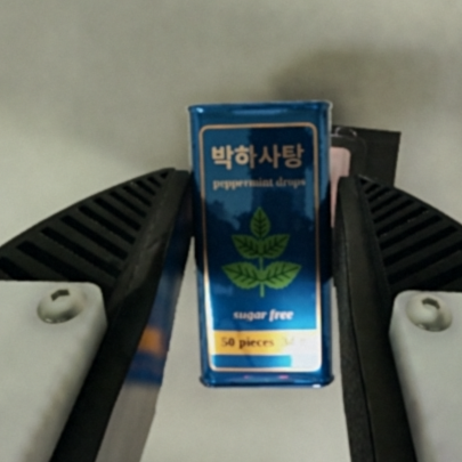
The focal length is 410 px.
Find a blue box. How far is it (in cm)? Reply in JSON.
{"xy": [235, 205], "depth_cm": 10.9}
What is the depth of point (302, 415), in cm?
16.3
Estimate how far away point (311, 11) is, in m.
0.142
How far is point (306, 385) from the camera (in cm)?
11.4
